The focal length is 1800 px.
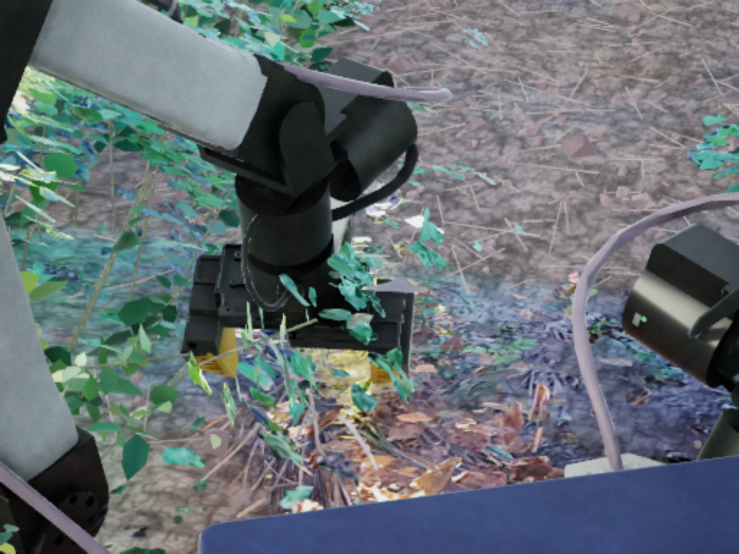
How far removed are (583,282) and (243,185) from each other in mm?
230

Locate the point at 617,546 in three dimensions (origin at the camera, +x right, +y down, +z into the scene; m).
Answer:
(0.106, 0.115, 0.768)

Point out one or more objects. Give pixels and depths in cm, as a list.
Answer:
- leafy plant (354, 290): 110.2 cm

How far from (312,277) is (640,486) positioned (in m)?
0.364

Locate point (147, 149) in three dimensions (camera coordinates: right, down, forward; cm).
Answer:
(-15.7, -9.0, 127.1)

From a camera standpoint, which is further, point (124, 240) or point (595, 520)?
point (124, 240)

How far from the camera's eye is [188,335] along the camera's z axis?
1.179 metres

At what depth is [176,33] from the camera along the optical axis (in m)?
0.956

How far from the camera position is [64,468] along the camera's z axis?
3.217 ft

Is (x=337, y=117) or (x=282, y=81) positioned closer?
(x=282, y=81)

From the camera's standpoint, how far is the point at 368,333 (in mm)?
1120

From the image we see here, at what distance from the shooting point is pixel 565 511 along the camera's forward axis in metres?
0.791

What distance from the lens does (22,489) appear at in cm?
94.6

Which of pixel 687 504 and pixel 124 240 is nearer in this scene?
pixel 687 504

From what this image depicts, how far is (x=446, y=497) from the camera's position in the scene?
80.0 cm

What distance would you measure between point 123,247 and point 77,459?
271 millimetres

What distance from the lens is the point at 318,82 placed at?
1.031 m

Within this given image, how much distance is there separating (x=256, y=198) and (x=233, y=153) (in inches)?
2.86
